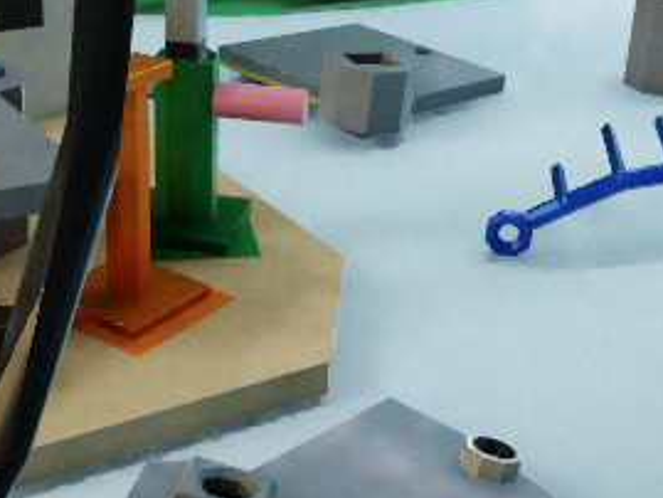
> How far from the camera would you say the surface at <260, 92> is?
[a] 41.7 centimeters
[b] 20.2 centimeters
[a]
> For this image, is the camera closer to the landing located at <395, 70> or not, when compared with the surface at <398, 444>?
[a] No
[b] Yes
[a]
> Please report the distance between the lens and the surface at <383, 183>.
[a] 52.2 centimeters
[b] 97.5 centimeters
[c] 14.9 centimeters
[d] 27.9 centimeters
[a]
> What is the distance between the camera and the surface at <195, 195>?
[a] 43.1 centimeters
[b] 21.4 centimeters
[a]
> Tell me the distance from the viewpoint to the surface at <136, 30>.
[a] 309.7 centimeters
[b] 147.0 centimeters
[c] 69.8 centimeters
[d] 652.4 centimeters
[c]
